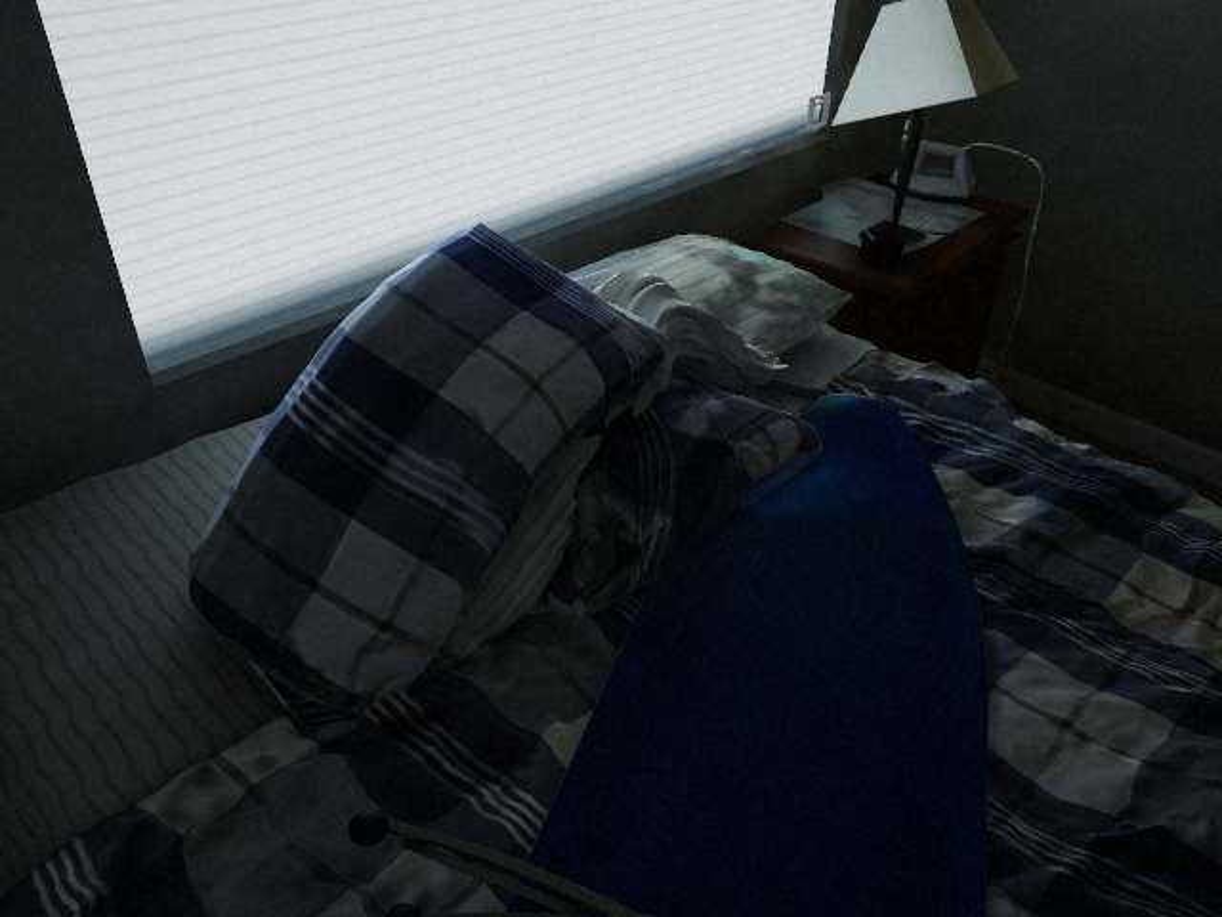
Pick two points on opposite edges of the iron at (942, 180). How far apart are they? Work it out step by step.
Actual size ≈ 13.9 cm
Endpoints: (937, 202), (951, 145)
Size in pixels = √((951 - 937)² + (202 - 145)²) = 59 px
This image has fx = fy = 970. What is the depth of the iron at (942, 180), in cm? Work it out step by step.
Depth = focal length · actual size / size in pixels = 970 · 13.9 / 59 = 228.5 cm
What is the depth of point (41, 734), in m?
0.980
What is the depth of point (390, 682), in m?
0.998
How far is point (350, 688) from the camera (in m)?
0.978
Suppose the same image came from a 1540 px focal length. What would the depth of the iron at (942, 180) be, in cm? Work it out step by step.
Depth = focal length · actual size / size in pixels = 1540 · 13.9 / 59 = 362.8 cm
